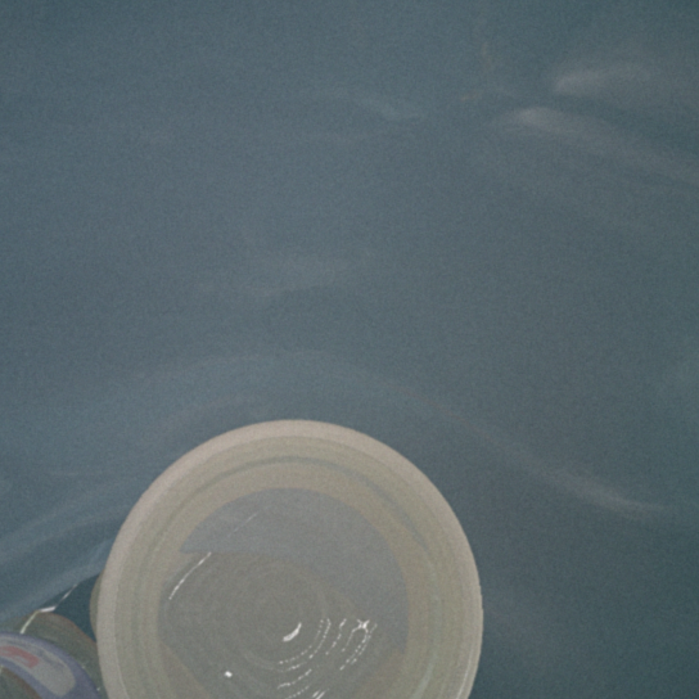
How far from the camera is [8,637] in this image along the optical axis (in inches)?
6.70

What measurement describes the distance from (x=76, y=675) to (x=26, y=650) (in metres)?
0.015

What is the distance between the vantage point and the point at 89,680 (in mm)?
177

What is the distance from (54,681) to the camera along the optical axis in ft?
0.507

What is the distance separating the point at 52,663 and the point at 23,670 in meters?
0.020

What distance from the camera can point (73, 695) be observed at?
0.160 metres

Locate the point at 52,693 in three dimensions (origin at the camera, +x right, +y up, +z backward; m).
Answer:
(-0.056, -0.065, -0.147)

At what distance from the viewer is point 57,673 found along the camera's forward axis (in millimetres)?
160

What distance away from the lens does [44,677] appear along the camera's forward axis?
0.151 meters

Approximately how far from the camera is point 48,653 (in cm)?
16.9

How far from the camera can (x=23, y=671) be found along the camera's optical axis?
14.4 centimetres

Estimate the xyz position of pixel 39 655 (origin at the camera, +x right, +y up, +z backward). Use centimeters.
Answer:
(-6.5, -6.4, -16.3)

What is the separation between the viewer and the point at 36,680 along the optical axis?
0.145 meters

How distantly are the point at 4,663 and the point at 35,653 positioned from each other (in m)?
0.023

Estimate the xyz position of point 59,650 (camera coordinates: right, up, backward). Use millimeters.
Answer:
(-66, -69, -178)
